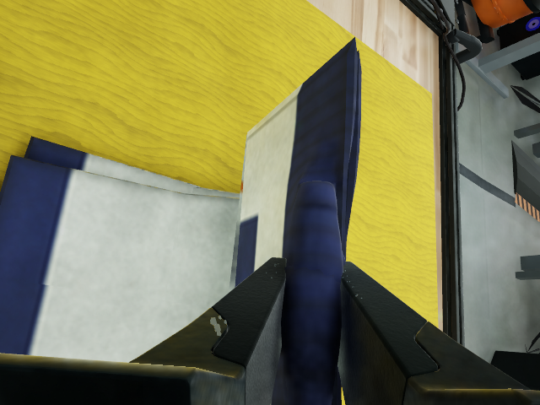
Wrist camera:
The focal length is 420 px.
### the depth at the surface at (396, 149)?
Around 377 millimetres.

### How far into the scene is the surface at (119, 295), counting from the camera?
Around 193 millimetres.

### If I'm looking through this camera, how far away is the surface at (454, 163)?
Around 625 millimetres.

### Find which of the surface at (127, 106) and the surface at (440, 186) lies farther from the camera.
The surface at (440, 186).

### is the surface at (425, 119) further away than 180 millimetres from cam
Yes.

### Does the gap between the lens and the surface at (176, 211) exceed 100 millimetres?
Yes.

